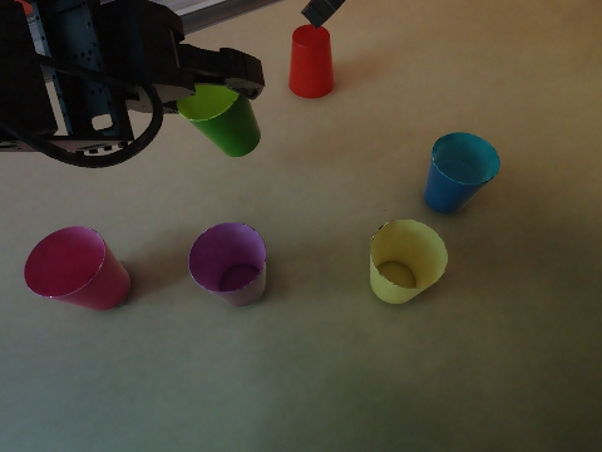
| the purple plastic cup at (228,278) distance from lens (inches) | 17.3 |
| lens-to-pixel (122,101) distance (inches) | 9.8 |
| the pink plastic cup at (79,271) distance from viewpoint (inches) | 17.0 |
